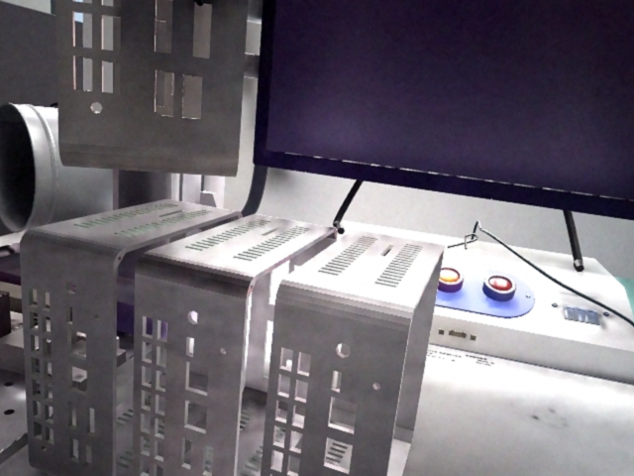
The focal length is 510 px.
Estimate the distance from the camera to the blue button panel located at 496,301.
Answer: About 50.7 cm
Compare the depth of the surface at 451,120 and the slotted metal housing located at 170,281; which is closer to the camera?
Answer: The slotted metal housing located at 170,281
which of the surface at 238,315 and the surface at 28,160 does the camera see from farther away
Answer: The surface at 28,160
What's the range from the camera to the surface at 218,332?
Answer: About 22.2 cm
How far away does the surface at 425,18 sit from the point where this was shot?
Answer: About 48.6 cm
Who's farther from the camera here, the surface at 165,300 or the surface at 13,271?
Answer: The surface at 13,271
